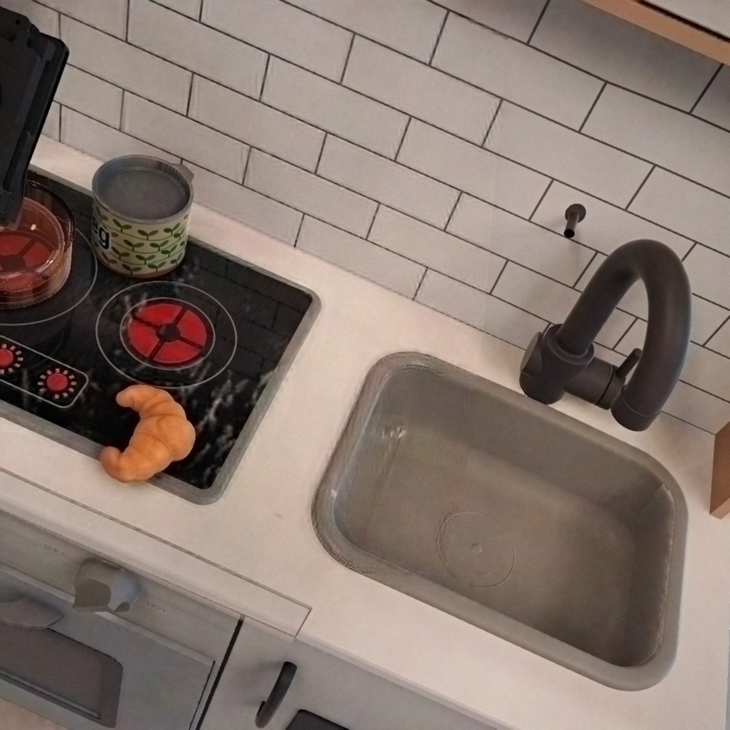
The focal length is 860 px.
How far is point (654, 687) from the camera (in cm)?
51.3
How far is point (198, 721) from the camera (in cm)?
68.1
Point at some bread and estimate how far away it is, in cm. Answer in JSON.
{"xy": [152, 442], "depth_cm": 49.3}
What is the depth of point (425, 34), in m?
0.51
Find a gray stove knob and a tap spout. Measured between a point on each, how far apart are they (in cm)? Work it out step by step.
Gray stove knob: at (117, 591), depth: about 50.7 cm
Tap spout: at (627, 405), depth: about 48.7 cm
Difference in the image plane: about 31.5 cm
Depth difference = 50.7 - 48.7 = 2.0 cm
Straight-line distance = sqrt(difference in the image plane^2 + depth difference^2) = sqrt(31.5^2 + 2.0^2) = 31.6 cm
